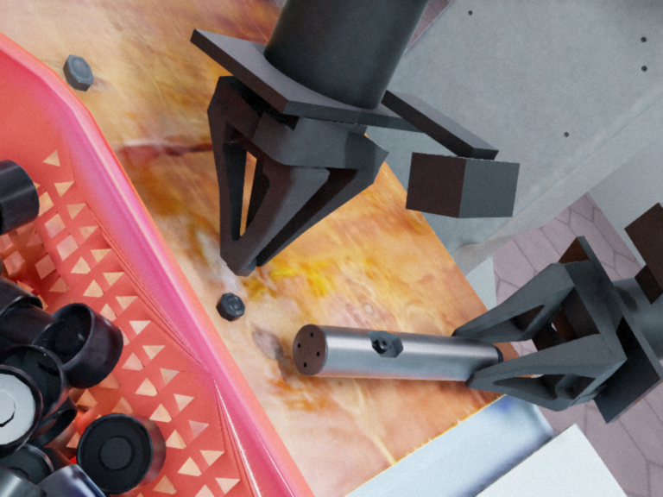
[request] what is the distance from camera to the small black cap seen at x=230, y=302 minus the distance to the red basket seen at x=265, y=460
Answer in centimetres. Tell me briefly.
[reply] I'd say 15.1 cm.
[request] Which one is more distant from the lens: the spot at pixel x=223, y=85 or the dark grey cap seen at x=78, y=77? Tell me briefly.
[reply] Farther: the dark grey cap seen at x=78, y=77
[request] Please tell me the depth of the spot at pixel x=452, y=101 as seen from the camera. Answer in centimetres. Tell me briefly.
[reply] Estimated at 68.2 cm.
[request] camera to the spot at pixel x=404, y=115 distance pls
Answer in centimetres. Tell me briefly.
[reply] Roughly 30.9 cm from the viewpoint.
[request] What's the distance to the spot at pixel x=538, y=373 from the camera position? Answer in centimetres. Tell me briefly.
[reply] The spot at pixel x=538, y=373 sits about 45.0 cm away.
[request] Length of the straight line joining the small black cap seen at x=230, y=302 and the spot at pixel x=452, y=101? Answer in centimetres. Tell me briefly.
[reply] approx 36.3 cm
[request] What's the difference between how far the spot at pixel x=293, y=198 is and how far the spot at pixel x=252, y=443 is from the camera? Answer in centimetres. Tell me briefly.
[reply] Looks like 8.7 cm.
